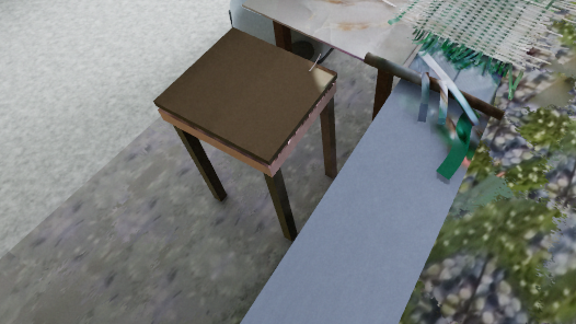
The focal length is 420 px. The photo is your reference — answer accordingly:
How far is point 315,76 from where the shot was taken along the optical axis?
127.0 cm

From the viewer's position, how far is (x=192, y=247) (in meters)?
1.718

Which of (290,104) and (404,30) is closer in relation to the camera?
(290,104)

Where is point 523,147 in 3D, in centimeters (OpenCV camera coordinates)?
(104.5, -6.1, 173.0)

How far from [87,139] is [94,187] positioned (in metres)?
0.268

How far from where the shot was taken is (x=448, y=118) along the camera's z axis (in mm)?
984

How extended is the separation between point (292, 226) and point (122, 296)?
0.636m

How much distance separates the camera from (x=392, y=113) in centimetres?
101.1

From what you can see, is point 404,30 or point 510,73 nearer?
point 510,73

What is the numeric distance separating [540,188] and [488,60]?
858mm

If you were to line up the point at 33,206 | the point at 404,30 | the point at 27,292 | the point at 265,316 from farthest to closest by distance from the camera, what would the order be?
the point at 33,206 > the point at 27,292 > the point at 404,30 > the point at 265,316

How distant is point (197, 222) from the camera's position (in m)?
1.769

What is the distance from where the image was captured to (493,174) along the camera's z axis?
1.687 metres

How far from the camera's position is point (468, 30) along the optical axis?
1.123 m

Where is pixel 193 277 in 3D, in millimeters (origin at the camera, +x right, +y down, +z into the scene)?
(-325, 408, 1659)

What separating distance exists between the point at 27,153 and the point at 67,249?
53.8cm

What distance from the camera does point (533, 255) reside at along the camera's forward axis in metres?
1.497

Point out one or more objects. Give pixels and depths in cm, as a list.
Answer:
- wooden stool [248,83]: 128.0 cm
- brown stick [401,72]: 104.3 cm
